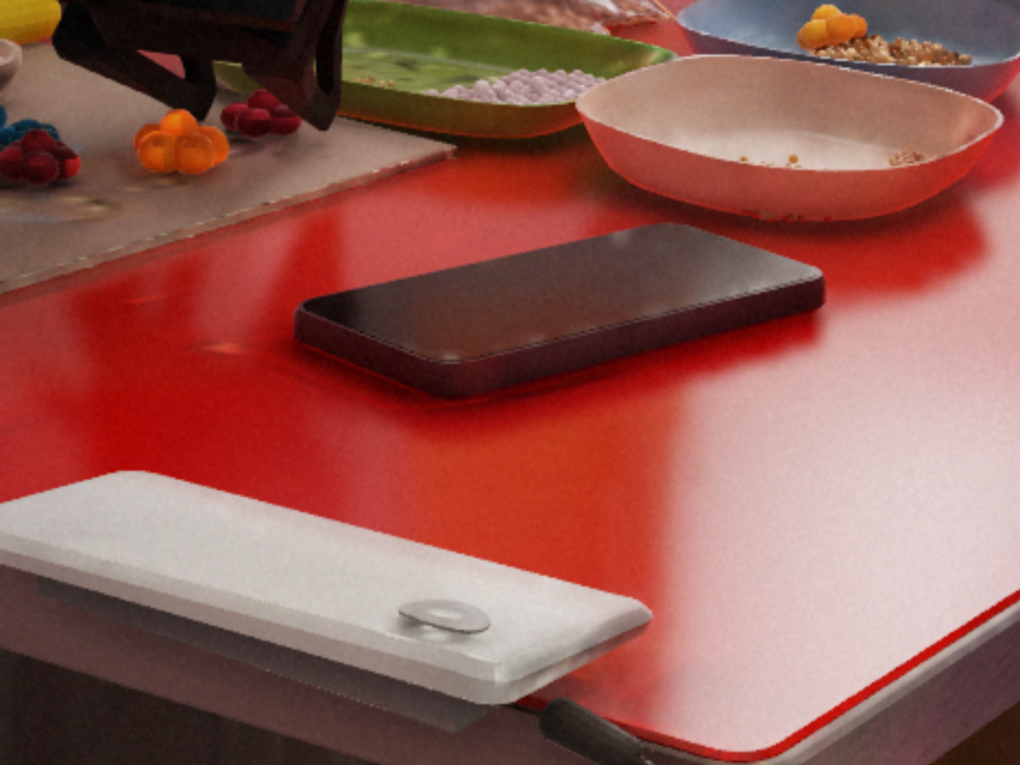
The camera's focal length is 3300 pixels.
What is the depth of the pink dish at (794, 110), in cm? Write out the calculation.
Actual size ≈ 13.4 cm
Opposite edges: (582, 117), (976, 160)
Apparent size = √((976 - 582)² + (160 - 117)²) = 396 px
Depth = focal length × actual size / apparent size = 3300 × 13.4 / 396 = 111.7 cm
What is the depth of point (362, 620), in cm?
72.9
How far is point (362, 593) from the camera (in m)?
0.745
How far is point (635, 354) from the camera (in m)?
0.962
